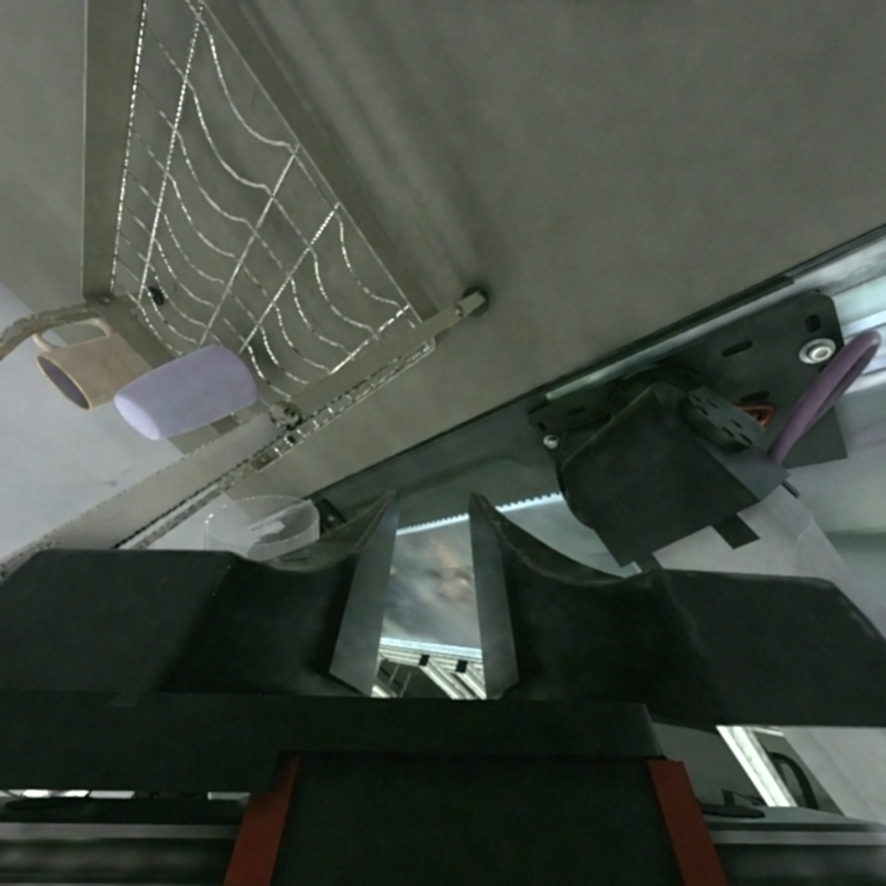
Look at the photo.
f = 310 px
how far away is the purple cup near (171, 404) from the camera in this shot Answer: 11.9 inches, roughly.
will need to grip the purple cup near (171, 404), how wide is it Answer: My estimate is 2.8 inches.
